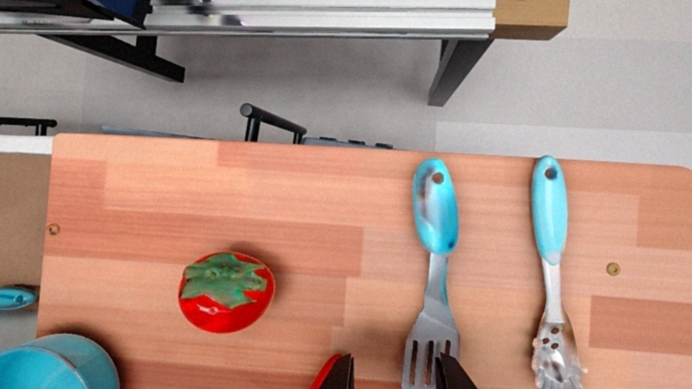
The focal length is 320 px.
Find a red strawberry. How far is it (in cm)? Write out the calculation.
Pixel: (240, 298)
Edge pixels: (226, 252), (226, 333)
Size in pixels = 333 - 252 = 81 px
True size ~ 3.8 cm
Depth = focal length * true size / size in pixels = 320 * 3.8 / 81 = 15.0 cm
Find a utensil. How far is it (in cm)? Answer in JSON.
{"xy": [24, 298], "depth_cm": 28.5}
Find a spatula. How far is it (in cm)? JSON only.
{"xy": [436, 326], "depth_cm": 18.0}
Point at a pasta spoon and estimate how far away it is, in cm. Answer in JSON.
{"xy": [564, 374], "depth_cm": 17.4}
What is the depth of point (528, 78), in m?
0.709
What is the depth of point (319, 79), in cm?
72.8
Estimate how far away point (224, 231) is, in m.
0.191
